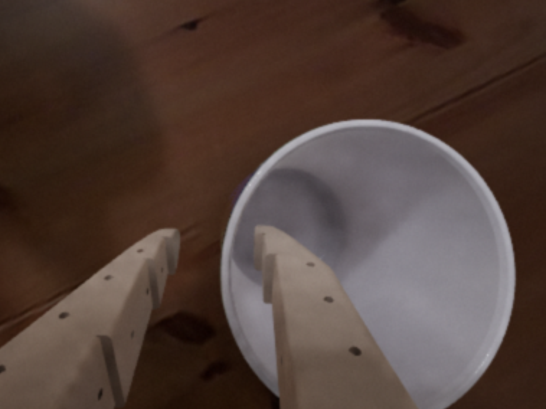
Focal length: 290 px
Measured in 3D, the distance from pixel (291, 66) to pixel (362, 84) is 47 mm.
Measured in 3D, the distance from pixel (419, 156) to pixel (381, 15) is 146 mm.
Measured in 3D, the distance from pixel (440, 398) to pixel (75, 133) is 193 mm.
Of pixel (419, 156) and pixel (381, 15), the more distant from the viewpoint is pixel (381, 15).
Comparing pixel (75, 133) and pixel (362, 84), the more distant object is pixel (362, 84).
